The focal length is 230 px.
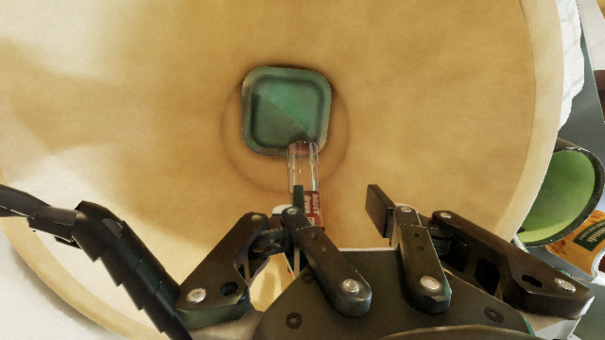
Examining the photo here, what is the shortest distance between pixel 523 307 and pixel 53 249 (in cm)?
22.8

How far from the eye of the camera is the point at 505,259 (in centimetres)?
8.9

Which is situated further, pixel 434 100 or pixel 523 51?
pixel 434 100

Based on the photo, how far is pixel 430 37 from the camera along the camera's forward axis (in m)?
0.15

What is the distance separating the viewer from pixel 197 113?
223mm

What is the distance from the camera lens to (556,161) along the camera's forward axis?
21.0 cm

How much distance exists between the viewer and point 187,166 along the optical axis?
22.4 cm

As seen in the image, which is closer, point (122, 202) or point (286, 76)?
point (122, 202)

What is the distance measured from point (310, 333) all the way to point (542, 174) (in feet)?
0.53

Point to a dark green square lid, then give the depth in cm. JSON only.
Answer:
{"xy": [289, 110], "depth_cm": 24.1}

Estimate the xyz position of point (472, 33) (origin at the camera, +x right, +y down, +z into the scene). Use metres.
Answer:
(0.097, -0.078, 0.129)

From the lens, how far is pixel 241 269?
0.10 meters

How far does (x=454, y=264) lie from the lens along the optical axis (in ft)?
0.38

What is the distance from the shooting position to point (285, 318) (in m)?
0.07

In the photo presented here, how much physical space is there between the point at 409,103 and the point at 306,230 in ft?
0.51

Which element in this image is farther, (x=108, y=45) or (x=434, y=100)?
(x=434, y=100)

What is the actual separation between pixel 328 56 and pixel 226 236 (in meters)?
0.19

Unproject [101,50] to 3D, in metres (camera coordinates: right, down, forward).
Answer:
(-0.124, -0.074, 0.140)
